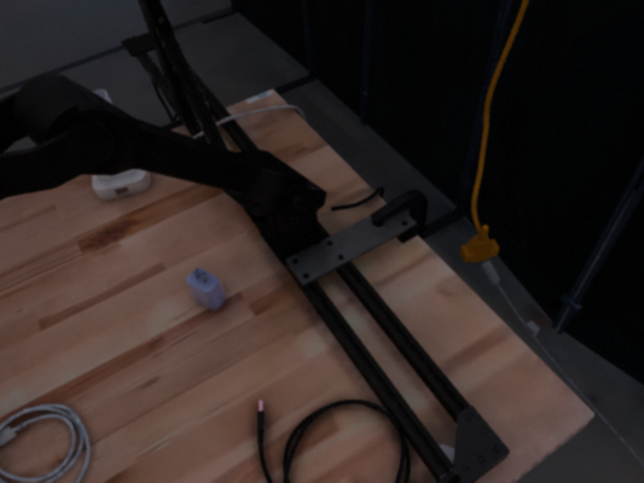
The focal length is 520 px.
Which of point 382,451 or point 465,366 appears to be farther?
point 465,366

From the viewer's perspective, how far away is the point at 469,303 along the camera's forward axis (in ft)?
2.20

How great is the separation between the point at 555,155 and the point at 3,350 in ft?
3.92

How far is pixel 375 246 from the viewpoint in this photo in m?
0.71

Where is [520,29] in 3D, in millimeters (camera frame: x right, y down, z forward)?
(476, -509, 1236)

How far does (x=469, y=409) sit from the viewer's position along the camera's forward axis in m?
0.56

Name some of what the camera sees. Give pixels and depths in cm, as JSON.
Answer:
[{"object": "black coiled cable", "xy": [288, 466], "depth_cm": 54.7}]

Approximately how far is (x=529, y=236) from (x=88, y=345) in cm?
123.0

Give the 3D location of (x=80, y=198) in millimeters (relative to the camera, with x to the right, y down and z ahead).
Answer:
(-388, -69, 848)

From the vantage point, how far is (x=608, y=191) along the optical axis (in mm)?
1130

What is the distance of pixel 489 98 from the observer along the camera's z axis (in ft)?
3.96

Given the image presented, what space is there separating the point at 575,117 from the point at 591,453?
0.86m

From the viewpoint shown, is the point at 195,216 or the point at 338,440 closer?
the point at 338,440

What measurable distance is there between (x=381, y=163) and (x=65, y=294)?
1517 millimetres

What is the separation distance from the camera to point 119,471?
1.881 ft

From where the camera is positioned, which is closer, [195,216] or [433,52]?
[195,216]

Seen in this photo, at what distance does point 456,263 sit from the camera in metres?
1.74

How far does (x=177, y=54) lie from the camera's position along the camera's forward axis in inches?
30.47
